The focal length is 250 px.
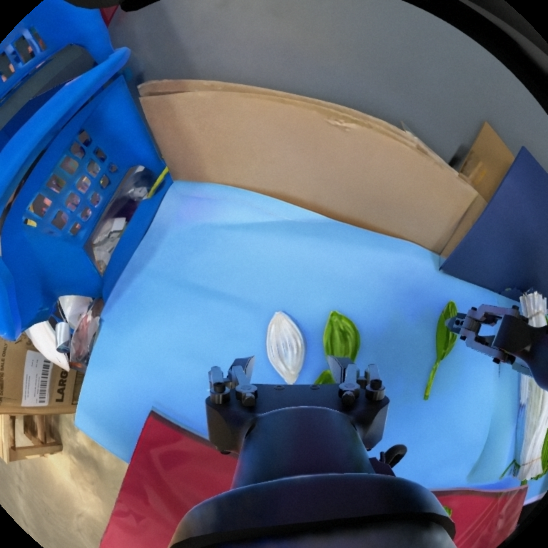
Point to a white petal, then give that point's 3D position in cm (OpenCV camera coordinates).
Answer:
(296,359), at (2.4, 9.2, 25.2)

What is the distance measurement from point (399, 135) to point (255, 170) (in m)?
0.18

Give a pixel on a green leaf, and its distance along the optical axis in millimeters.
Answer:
(335, 333), 263 millimeters

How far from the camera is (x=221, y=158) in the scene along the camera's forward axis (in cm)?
28.3

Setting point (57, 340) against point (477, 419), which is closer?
point (477, 419)

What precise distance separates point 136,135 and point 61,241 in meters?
0.19

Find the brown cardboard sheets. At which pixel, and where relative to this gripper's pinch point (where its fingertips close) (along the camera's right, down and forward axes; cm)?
(274,170), offset (-1.6, -20.7, 6.6)

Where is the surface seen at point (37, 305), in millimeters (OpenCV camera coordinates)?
(-285, 37, 198)

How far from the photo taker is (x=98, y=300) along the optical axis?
37.0 centimetres

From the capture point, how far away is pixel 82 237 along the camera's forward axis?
275 mm

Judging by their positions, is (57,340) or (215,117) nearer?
(215,117)

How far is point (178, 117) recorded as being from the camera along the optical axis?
23.5 cm

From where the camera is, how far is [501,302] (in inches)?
10.61

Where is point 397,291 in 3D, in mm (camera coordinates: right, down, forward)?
(155, 22, 283)

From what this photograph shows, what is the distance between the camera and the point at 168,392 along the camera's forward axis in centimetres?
24.4

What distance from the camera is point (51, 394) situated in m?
0.42

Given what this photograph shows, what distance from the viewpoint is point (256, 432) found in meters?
0.07

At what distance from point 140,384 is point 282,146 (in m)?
0.33

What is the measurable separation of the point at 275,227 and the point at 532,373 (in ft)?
1.03

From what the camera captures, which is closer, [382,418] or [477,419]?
[382,418]
